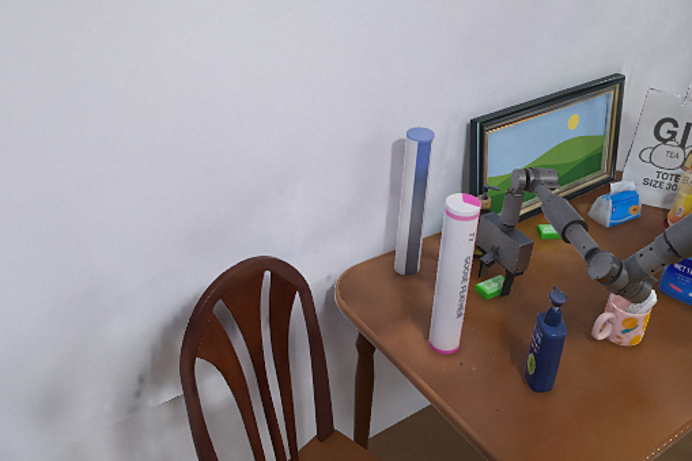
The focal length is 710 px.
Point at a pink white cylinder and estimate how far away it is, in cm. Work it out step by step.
Pixel: (450, 302)
Edges: (436, 279), (468, 284)
Span in the image = sqrt((468 - 436)**2 + (284 - 279)**2) = 32 px
Physical span ~ 7.0 cm
Depth = focal length * physical span / span in the image = 710 * 7.0 / 32 = 155.3 cm
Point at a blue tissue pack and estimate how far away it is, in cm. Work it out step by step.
Pixel: (607, 215)
Edges: (588, 212), (641, 195)
Span in the image = sqrt((641 - 588)**2 + (212 - 195)**2) = 56 px
Physical span ~ 16.4 cm
Depth = focal length * physical span / span in the image = 710 * 16.4 / 56 = 207.9 cm
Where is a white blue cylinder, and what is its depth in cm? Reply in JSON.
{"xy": [407, 231], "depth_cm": 178.2}
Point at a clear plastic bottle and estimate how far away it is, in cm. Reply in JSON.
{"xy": [685, 189], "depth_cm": 201.9}
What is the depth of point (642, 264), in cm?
132.4
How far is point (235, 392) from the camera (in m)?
1.52
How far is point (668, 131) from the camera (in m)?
2.09
